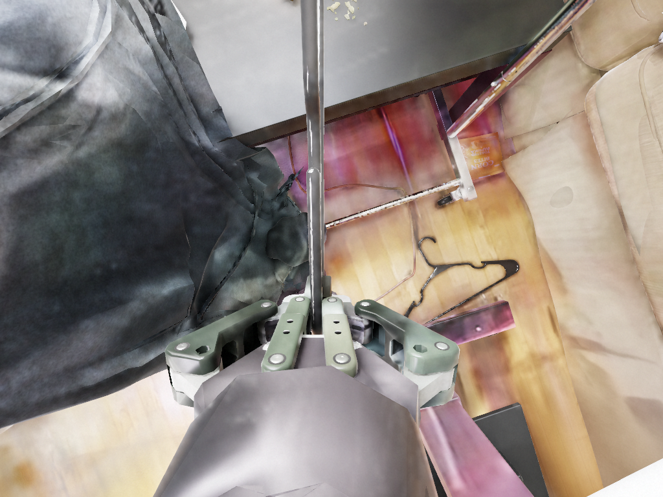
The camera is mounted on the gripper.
the clothes rack near (521, 59) depth value: 476 mm.
foreground pick, the spot at pixel (129, 484) vs the spot at pixel (19, 307): The spot at pixel (19, 307).
the hanger near (512, 270) observed depth: 910 mm.
nearer of the spot at pixel (170, 245) and the spot at pixel (489, 342): The spot at pixel (170, 245).
camera proximity the spot at pixel (600, 28) vs the spot at pixel (140, 389): The spot at pixel (600, 28).
